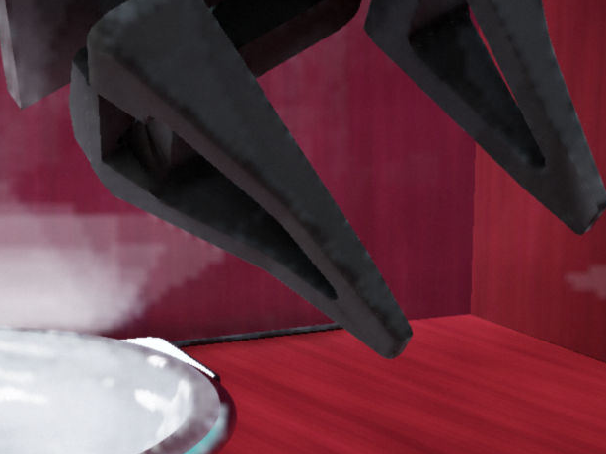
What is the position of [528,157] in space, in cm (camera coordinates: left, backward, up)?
(-4.6, -30.1, 1.4)

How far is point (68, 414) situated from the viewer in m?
0.471

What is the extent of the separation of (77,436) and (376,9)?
0.200 meters

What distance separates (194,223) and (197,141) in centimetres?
3.8

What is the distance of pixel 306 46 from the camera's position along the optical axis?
1.100 ft

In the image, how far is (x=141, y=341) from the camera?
63.5cm

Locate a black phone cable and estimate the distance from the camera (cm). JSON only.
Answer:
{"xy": [260, 334], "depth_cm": 67.2}

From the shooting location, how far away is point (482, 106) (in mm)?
312

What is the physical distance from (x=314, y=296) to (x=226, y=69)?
5.1 centimetres

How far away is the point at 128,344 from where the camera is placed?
468 mm

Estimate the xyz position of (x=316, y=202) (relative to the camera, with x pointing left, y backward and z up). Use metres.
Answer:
(-0.002, -0.266, 0.004)

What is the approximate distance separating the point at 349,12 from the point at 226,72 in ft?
0.259

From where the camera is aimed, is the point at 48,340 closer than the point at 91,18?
No

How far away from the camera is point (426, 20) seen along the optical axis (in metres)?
0.323

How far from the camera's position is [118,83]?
26.5 cm

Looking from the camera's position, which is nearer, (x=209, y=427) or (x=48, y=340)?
(x=209, y=427)

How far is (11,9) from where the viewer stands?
284 mm

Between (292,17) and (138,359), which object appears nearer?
(292,17)
